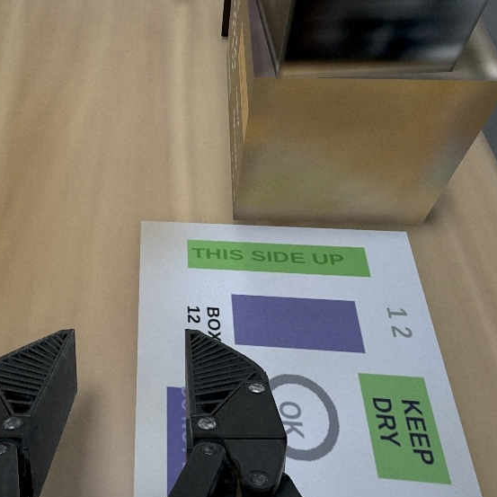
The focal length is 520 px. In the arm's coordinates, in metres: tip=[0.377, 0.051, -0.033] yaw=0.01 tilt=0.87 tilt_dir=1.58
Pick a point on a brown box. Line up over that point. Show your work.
Brown box: pixel (404, 125)
Where the gripper would land: (150, 391)
Gap right in the image ≈ 0.114 m
Gap up in the image ≈ 0.098 m
Image right, in the arm's axes = (cos(yaw), sin(yaw)) = (cos(0.01), sin(0.01)) = (1.000, 0.010)
Image up, in the arm's axes = (-sin(yaw), cos(yaw)) = (-0.010, 1.000)
Move = gap right × image right + gap up × image up = 0.114 × (1.000, 0.010) + 0.098 × (-0.010, 1.000) = (0.113, 0.099) m
Goal = tip + move = (0.377, 0.051) + (0.113, 0.099) = (0.490, 0.150) m
Distance to move = √(0.113² + 0.099²) = 0.150 m
Already lined up (within 0.02 m)? 0.150 ≥ 0.02, so no
